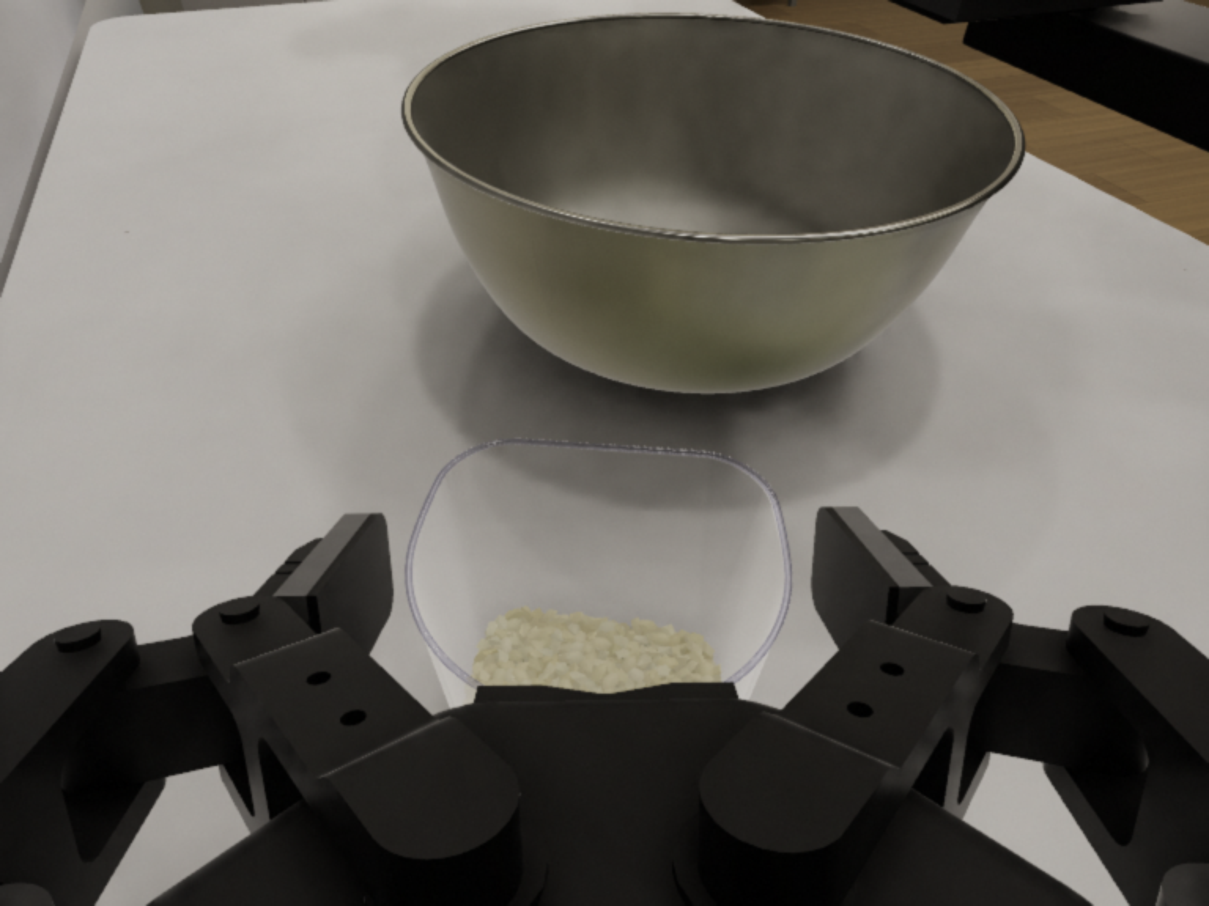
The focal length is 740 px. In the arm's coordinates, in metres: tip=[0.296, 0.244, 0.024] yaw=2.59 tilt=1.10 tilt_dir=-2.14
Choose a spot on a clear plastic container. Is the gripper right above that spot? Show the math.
Clear plastic container: pixel (506, 519)
Going straight down, the gripper lands at: (599, 654)
Gap right in the picture ≈ -0.022 m
Gap up in the picture ≈ 0.013 m
Picture right, in the arm's axes = (cos(yaw), sin(yaw)) = (cos(2.59), sin(2.59)) = (-0.852, 0.524)
Picture up, in the arm's axes = (-sin(yaw), cos(yaw)) = (-0.524, -0.852)
Move = gap right * picture right + gap up * picture up = -0.022 * (-0.852, 0.524) + 0.013 * (-0.524, -0.852) = (0.012, -0.023) m
New position = tip + move = (0.296, 0.244) + (0.012, -0.023) = (0.308, 0.221) m
Length of the move = sqrt(0.012^2 + (-0.023)^2) = 0.026 m
Lined up (within 0.02 m)? 0.026 >= 0.02, so no
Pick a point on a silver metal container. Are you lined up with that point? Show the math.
Silver metal container: pixel (688, 139)
Going straight down, the gripper lands at: (599, 654)
Gap right in the picture ≈ 0.048 m
Gap up in the picture ≈ 0.279 m
Picture right, in the arm's axes = (cos(yaw), sin(yaw)) = (cos(2.59), sin(2.59)) = (-0.852, 0.524)
Picture up, in the arm's axes = (-sin(yaw), cos(yaw)) = (-0.524, -0.852)
Move = gap right * picture right + gap up * picture up = 0.048 * (-0.852, 0.524) + 0.279 * (-0.524, -0.852) = (-0.187, -0.213) m
New position = tip + move = (0.296, 0.244) + (-0.187, -0.213) = (0.109, 0.031) m
Length of the move = sqrt((-0.187)^2 + (-0.213)^2) = 0.283 m
Lined up (within 0.02 m)? 0.283 >= 0.02, so no
